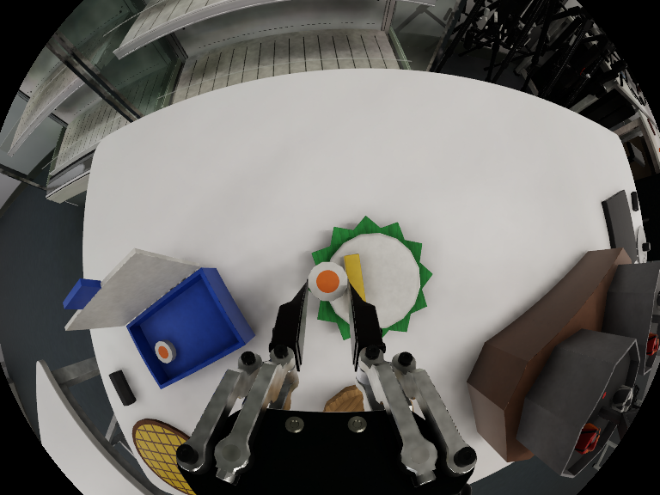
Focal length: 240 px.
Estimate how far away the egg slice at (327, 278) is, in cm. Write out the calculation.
Physical size ≈ 2.3 cm
Edges: (327, 262), (327, 300)
Size in the image = 300 - 262 = 38 px
Distance = focal length · physical size / size in the image = 240 · 2.3 / 38 = 14.5 cm
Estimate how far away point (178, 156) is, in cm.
22.8
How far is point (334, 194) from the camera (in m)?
0.224
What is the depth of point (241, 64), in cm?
70.5
